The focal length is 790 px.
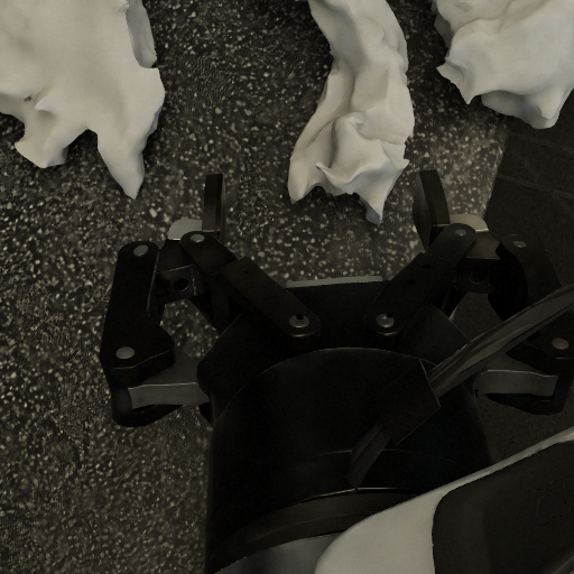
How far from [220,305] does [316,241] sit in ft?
0.582

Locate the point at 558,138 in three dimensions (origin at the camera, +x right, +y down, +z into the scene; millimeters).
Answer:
(463, -253, 1347)

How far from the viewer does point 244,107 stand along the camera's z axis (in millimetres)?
449

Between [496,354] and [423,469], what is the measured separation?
0.100 ft

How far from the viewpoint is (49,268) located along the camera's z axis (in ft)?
1.427

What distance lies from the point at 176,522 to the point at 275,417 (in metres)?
0.236

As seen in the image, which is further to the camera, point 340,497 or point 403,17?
point 403,17

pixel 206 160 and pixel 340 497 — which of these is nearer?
pixel 340 497

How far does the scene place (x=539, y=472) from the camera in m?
0.130

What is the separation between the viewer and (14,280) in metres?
0.435

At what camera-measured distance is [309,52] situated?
455 millimetres

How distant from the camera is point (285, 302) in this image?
23.8 cm

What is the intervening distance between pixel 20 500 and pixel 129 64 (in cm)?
22.9

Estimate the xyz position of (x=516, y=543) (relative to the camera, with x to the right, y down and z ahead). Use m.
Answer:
(0.037, 0.041, 0.126)

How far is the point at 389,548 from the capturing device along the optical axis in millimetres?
140

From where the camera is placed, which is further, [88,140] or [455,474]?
[88,140]

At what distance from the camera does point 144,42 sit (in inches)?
16.70
